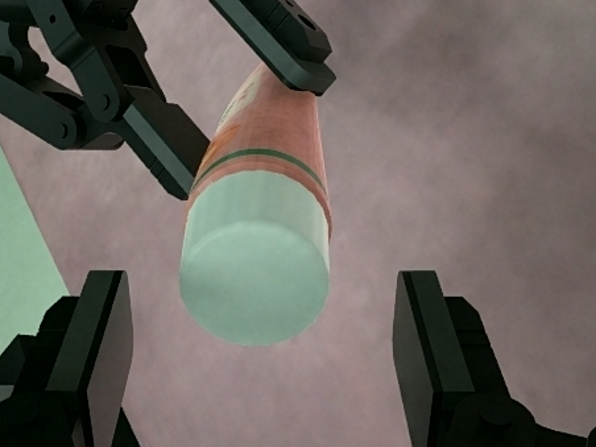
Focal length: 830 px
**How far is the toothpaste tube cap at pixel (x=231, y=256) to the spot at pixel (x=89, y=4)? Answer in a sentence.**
The direct distance between the toothpaste tube cap at pixel (x=231, y=256) and the spot at pixel (x=89, y=4) works out to 0.123m.

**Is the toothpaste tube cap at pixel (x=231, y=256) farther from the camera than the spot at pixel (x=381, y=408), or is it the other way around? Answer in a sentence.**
Of the toothpaste tube cap at pixel (x=231, y=256) and the spot at pixel (x=381, y=408), the more distant from the viewpoint is the spot at pixel (x=381, y=408).

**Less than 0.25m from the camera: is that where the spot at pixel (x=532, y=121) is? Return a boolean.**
false

